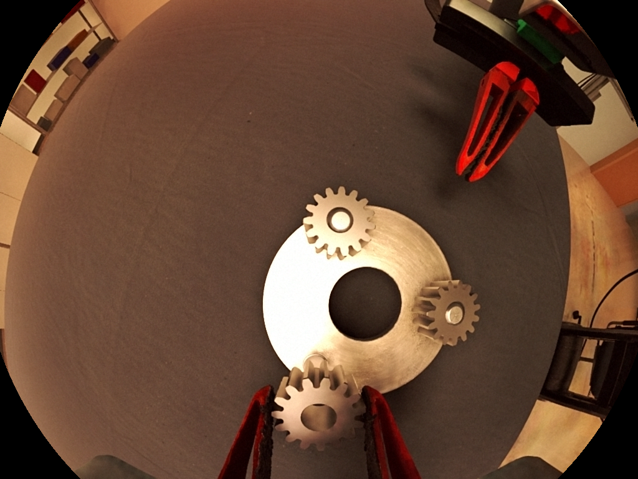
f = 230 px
Are my finger tips less than 20 cm off from the silver gear at pixel [450, 333]? True or false?
Answer:
True
